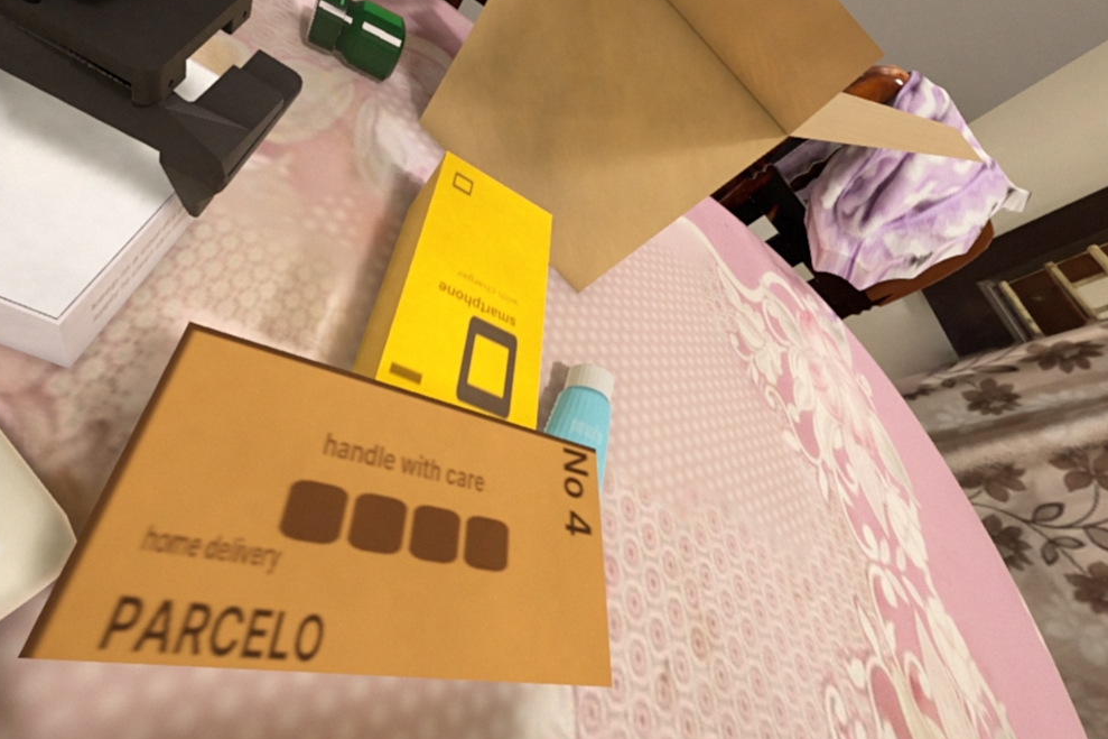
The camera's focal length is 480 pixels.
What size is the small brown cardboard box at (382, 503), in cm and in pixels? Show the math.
Actual span ≈ 15.6 cm
Edge pixels: (103, 489), (600, 514)
Span in the image = √((600 − 103)² + (514 − 489)²) = 498 px
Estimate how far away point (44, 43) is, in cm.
13.1
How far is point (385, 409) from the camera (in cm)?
16.0
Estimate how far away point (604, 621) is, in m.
0.167
